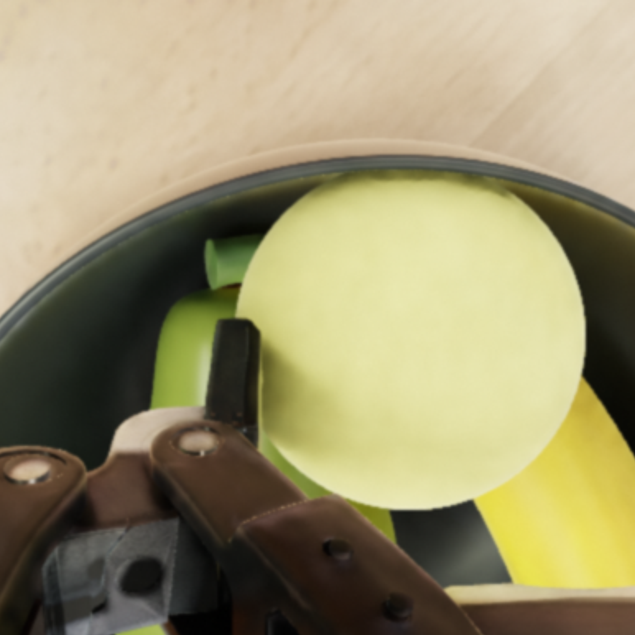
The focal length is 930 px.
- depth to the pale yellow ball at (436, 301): 13.3 cm
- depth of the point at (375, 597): 8.1 cm
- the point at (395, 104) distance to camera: 20.2 cm
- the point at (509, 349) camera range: 13.5 cm
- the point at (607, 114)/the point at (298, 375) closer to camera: the point at (298, 375)
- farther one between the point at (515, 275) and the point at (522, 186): the point at (522, 186)
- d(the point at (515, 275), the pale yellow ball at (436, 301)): 1.4 cm
